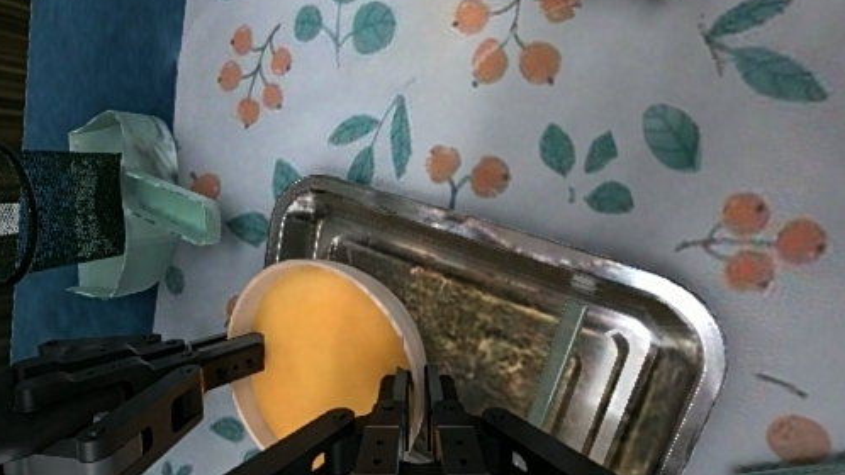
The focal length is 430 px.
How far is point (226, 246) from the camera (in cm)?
32.5
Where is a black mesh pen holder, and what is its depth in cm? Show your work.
Pixel: (33, 243)
Edge pixels: (36, 149), (36, 271)
Apparent size = 271 − 149 = 122 px
Physical size ≈ 7.8 cm
Depth = focal length × physical size / apparent size = 430 × 7.8 / 122 = 27.5 cm
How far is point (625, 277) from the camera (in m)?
0.203
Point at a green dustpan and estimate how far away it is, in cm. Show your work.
Pixel: (143, 260)
Edge pixels: (141, 291), (145, 115)
Apparent size = √((145 − 141)² + (291 − 115)²) = 176 px
Physical size ≈ 13.8 cm
Depth = focal length × physical size / apparent size = 430 × 13.8 / 176 = 33.7 cm
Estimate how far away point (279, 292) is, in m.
0.241
